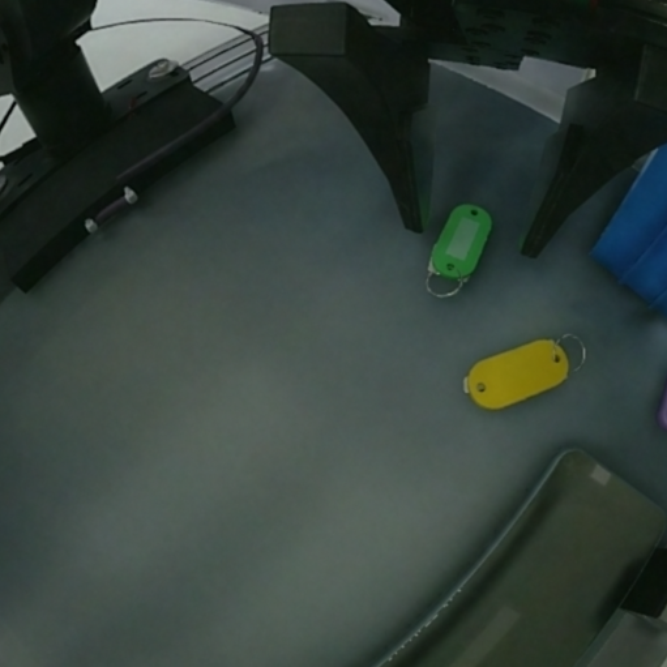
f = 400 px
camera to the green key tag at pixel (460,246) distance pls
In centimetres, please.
18.2 cm

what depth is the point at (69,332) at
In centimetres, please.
19.1 cm

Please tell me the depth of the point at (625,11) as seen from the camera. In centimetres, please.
4.4 cm

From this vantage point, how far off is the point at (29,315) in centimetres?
19.8 cm

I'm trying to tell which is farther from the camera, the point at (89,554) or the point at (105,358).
The point at (105,358)

